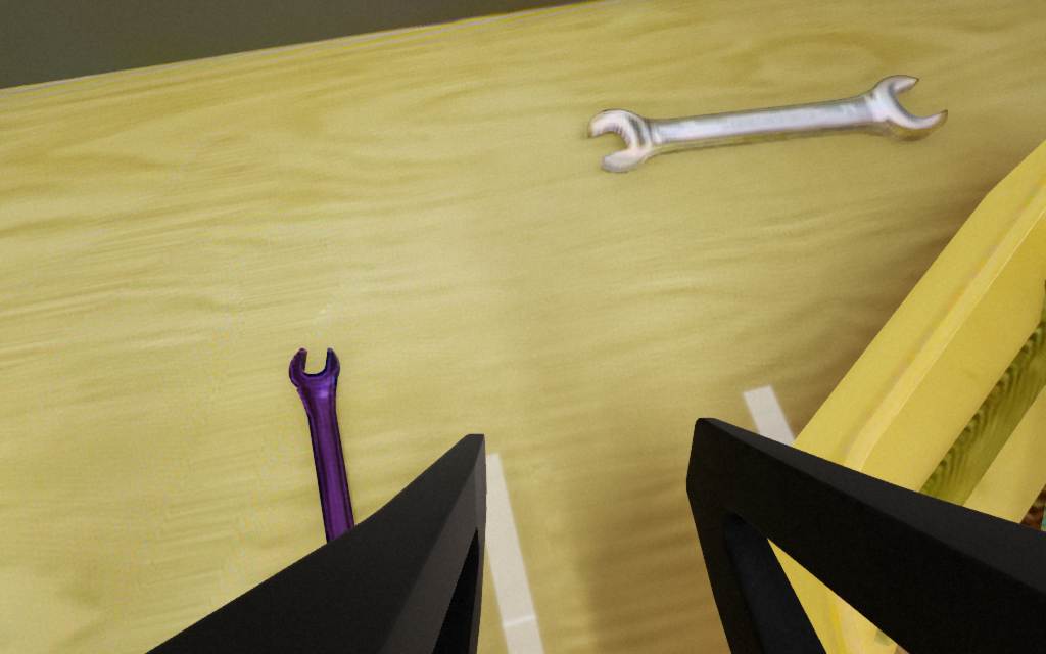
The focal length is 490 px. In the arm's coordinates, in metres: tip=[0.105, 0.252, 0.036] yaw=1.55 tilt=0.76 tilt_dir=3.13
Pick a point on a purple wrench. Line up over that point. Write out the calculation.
Purple wrench: at (324, 438)
Where the gripper would land: (556, 487)
Error right in the image ≈ -0.079 m
Error up in the image ≈ 0.016 m
Image right, in the arm's axes = (cos(yaw), sin(yaw)) = (cos(1.55), sin(1.55)) = (0.021, 1.000)
Image up, in the arm's axes = (-sin(yaw), cos(yaw)) = (-1.000, 0.021)
Move = error right × image right + error up × image up = -0.079 × (0.021, 1.000) + 0.016 × (-1.000, 0.021) = (-0.018, -0.079) m
Goal = tip + move = (0.105, 0.252) + (-0.018, -0.079) = (0.087, 0.173) m
Distance to move = √((-0.018)² + (-0.079)²) = 0.081 m
Lined up before moving (within 0.02 m)? 0.081 ≥ 0.02, so no
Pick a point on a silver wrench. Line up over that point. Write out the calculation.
Silver wrench: at (639, 141)
Where the gripper would land: (556, 487)
Error right in the image ≈ 0.038 m
Error up in the image ≈ 0.140 m
Image right, in the arm's axes = (cos(yaw), sin(yaw)) = (cos(1.55), sin(1.55)) = (0.021, 1.000)
Image up, in the arm's axes = (-sin(yaw), cos(yaw)) = (-1.000, 0.021)
Move = error right × image right + error up × image up = 0.038 × (0.021, 1.000) + 0.140 × (-1.000, 0.021) = (-0.139, 0.041) m
Goal = tip + move = (0.105, 0.252) + (-0.139, 0.041) = (-0.034, 0.293) m
Distance to move = √((-0.139)² + 0.041²) = 0.145 m
Lined up before moving (within 0.02 m)? 0.145 ≥ 0.02, so no
